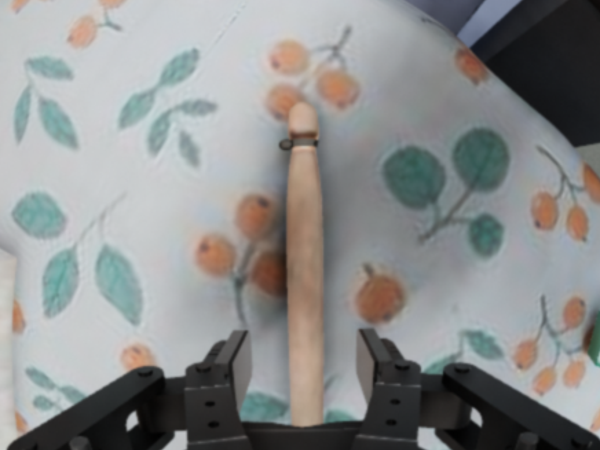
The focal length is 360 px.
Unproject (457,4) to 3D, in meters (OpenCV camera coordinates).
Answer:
(0.177, -0.253, 0.329)

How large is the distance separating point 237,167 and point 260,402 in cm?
12.4

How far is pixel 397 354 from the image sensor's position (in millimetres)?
125

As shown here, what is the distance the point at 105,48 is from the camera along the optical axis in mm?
168

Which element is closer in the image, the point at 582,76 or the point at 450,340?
the point at 450,340

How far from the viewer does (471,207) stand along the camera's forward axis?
6.70 inches

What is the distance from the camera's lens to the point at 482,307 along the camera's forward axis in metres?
0.173

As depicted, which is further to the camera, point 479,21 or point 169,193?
point 479,21

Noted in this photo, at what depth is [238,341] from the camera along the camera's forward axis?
131 mm

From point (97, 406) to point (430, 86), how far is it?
0.193 metres

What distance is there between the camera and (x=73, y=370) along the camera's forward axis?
17.7cm

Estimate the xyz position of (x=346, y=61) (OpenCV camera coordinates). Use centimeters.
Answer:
(2.3, -8.3, 16.7)

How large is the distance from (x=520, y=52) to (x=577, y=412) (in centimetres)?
30.5

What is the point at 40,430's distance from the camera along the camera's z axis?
6.1cm

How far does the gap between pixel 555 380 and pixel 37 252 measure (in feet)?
1.085

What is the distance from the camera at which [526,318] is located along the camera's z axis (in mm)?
173

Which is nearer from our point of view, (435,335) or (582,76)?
(435,335)
